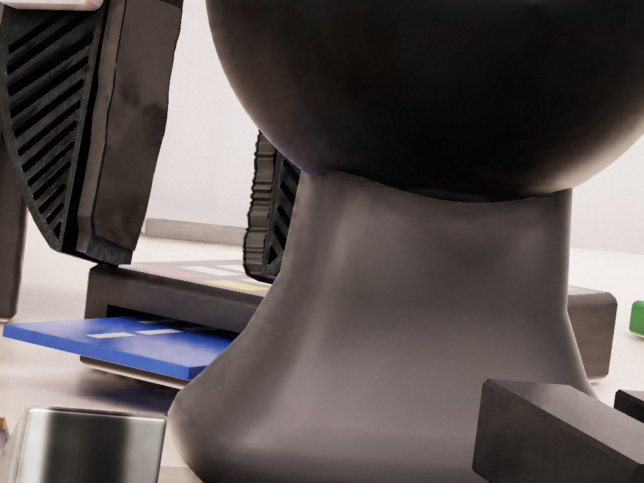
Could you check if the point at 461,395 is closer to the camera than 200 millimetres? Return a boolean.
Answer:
False
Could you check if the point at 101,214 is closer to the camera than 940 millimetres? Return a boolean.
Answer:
True
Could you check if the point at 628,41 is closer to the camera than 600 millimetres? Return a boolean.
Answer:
True
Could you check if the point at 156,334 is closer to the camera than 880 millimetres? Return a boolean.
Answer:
True
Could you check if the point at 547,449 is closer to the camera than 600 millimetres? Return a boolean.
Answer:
True
